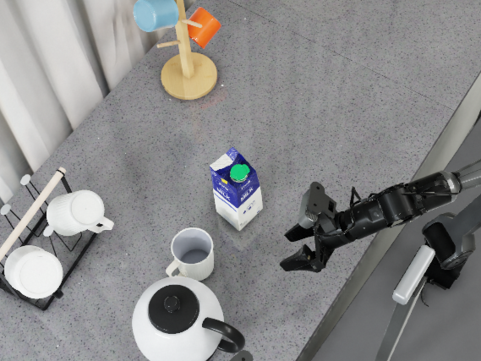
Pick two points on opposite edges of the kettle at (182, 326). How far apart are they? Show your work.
Physical size ≈ 16.7 cm
Opposite edges: (143, 354), (218, 302)
Size in pixels = sqrt((218 - 143)^2 + (354 - 302)^2) = 91 px
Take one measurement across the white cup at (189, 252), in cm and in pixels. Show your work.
Physical size ≈ 8.6 cm
Opposite edges: (170, 250), (213, 256)
Size in pixels = sqrt((213 - 170)^2 + (256 - 250)^2) = 43 px
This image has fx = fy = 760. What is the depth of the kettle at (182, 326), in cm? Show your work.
Depth = focal length * physical size / size in pixels = 760 * 16.7 / 91 = 139.5 cm
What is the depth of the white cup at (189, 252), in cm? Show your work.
Depth = focal length * physical size / size in pixels = 760 * 8.6 / 43 = 152.0 cm
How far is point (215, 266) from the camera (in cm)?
158.6
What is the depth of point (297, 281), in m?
1.569
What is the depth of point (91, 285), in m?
1.569
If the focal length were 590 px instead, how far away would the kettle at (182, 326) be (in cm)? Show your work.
Depth = focal length * physical size / size in pixels = 590 * 16.7 / 91 = 108.3 cm
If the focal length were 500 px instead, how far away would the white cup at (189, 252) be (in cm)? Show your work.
Depth = focal length * physical size / size in pixels = 500 * 8.6 / 43 = 100.0 cm
